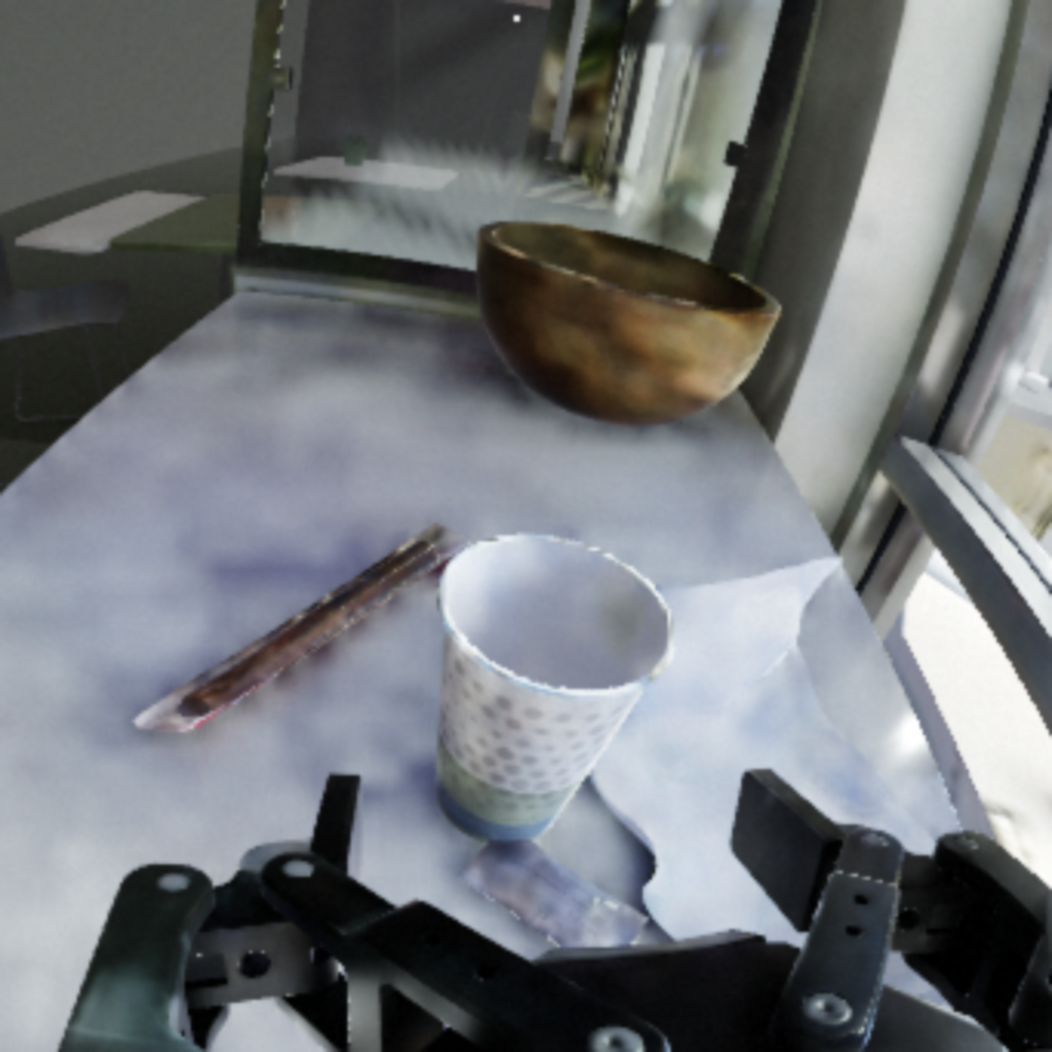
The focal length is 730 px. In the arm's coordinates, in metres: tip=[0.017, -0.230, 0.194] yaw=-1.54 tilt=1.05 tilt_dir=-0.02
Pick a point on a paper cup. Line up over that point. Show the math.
Paper cup: pixel (533, 730)
Spot straight below the gripper: (458, 991)
Error right in the image ≈ 0.014 m
Error up in the image ≈ 0.061 m
Image right, in the arm's axes = (cos(yaw), sin(yaw)) = (cos(-1.54), sin(-1.54)) = (0.031, -1.000)
Image up, in the arm's axes = (-sin(yaw), cos(yaw)) = (1.000, 0.031)
Move = error right × image right + error up × image up = 0.014 × (0.031, -1.000) + 0.061 × (1.000, 0.031) = (0.061, -0.012) m
New position = tip + move = (0.017, -0.230) + (0.061, -0.012) = (0.078, -0.242) m
Distance to move = √(0.061² + (-0.012)²) = 0.062 m
Lined up before the move (within 0.02 m)? 0.062 ≥ 0.02, so no
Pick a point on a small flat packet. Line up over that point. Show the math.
Small flat packet: pixel (549, 884)
Spot straight below the gripper: (458, 991)
Error right in the image ≈ 0.038 m
Error up in the image ≈ 0.046 m
Image right, in the arm's axes = (cos(yaw), sin(yaw)) = (cos(-1.54), sin(-1.54)) = (0.031, -1.000)
Image up, in the arm's axes = (-sin(yaw), cos(yaw)) = (1.000, 0.031)
Move = error right × image right + error up × image up = 0.038 × (0.031, -1.000) + 0.046 × (1.000, 0.031) = (0.047, -0.037) m
New position = tip + move = (0.017, -0.230) + (0.047, -0.037) = (0.064, -0.267) m
Distance to move = √(0.047² + (-0.037)²) = 0.060 m
Lined up before the move (within 0.02 m)? 0.060 ≥ 0.02, so no
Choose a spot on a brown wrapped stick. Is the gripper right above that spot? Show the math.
Brown wrapped stick: pixel (302, 625)
Spot straight below the gripper: (458, 991)
Error right in the image ≈ -0.077 m
Error up in the image ≈ 0.187 m
Image right, in the arm's axes = (cos(yaw), sin(yaw)) = (cos(-1.54), sin(-1.54)) = (0.031, -1.000)
Image up, in the arm's axes = (-sin(yaw), cos(yaw)) = (1.000, 0.031)
Move = error right × image right + error up × image up = -0.077 × (0.031, -1.000) + 0.187 × (1.000, 0.031) = (0.185, 0.083) m
New position = tip + move = (0.017, -0.230) + (0.185, 0.083) = (0.202, -0.147) m
Distance to move = √(0.185² + 0.083²) = 0.203 m
Lined up (within 0.02 m)? 0.203 ≥ 0.02, so no
